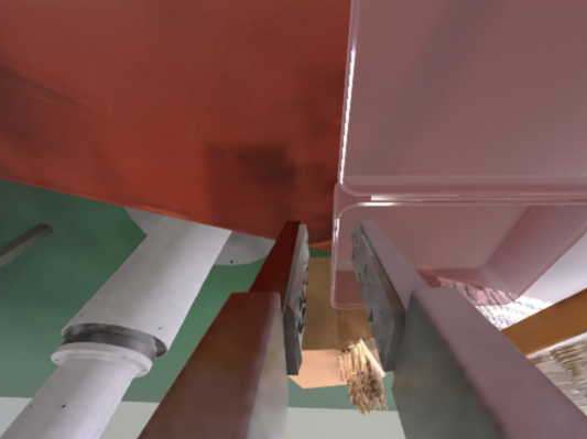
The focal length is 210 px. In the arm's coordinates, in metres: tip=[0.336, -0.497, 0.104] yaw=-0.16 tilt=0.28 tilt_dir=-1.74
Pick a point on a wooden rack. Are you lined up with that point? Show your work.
Wooden rack: at (569, 320)
Spot straight below the gripper: (327, 210)
Gap right in the picture: about 0.157 m
Gap up in the picture: about -0.079 m
Picture right, in the arm's axes = (cos(yaw), sin(yaw)) = (cos(-0.16), sin(-0.16)) = (0.987, -0.159)
Picture up, in the arm's axes = (-sin(yaw), cos(yaw)) = (0.159, 0.987)
Move = gap right * picture right + gap up * picture up = 0.157 * (0.987, -0.159) + (-0.079) * (0.159, 0.987) = (0.142, -0.103) m
Target = tip + move = (0.336, -0.497) + (0.142, -0.103) = (0.478, -0.600) m
Length of the move = sqrt(0.142^2 + (-0.103)^2) = 0.175 m
Lined up (within 0.02 m)? 0.175 >= 0.02, so no
